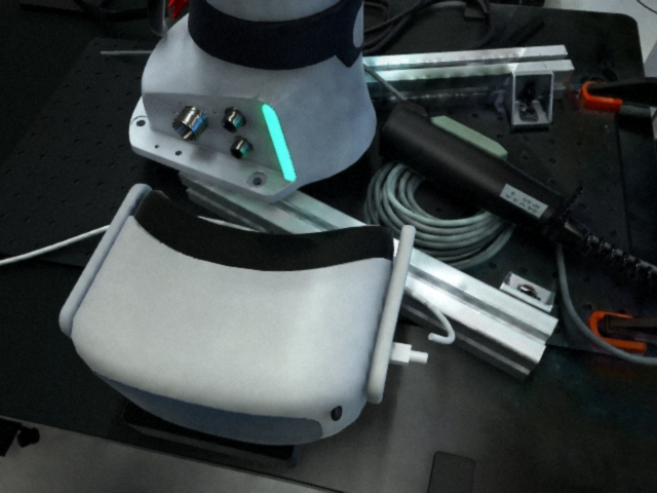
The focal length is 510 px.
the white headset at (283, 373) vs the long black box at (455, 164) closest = white headset
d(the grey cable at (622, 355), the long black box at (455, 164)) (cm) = 19.1
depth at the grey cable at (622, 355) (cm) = 33.7
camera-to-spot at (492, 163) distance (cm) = 42.7
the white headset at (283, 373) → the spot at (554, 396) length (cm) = 23.3
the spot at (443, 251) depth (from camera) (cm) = 42.5
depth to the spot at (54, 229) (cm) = 47.7
